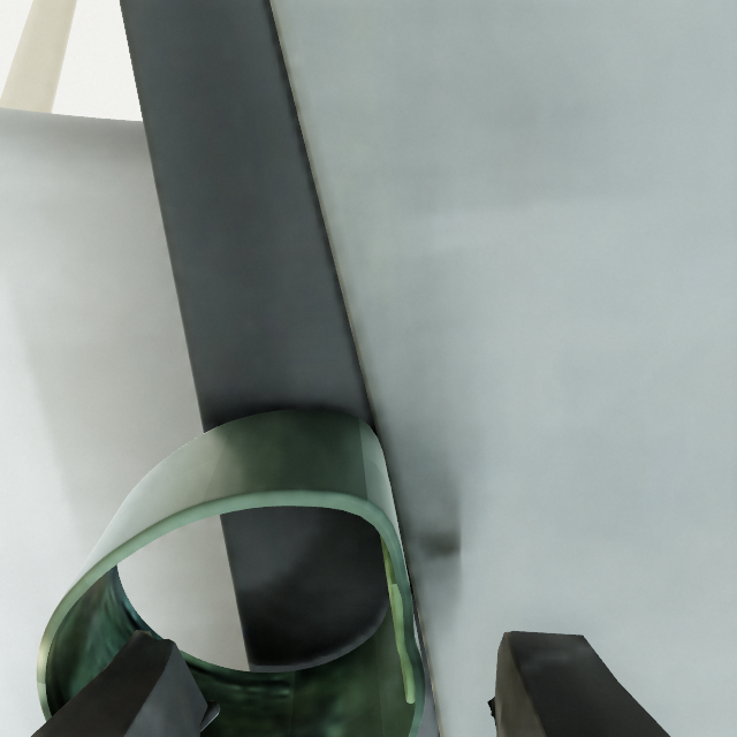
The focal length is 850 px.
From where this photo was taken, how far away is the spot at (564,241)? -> 8.8 centimeters
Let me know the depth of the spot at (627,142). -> 8.3 centimeters
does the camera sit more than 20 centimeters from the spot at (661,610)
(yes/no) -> no
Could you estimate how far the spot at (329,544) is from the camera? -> 10.7 centimeters
